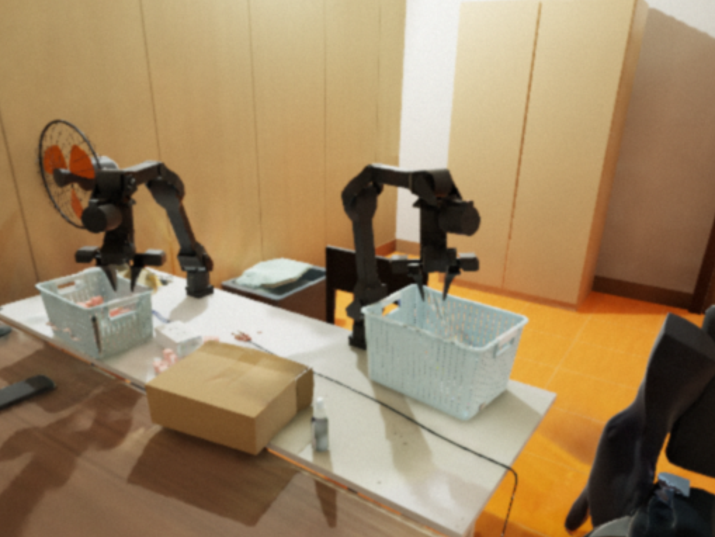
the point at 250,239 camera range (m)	3.16
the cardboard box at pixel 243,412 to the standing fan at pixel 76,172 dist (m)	1.36
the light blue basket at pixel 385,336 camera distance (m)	1.16
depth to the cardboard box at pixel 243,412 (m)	0.95
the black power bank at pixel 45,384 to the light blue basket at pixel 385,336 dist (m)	0.77
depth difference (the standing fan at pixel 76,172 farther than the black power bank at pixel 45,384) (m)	0.71
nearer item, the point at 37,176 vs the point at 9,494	point at 9,494
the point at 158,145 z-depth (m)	2.54
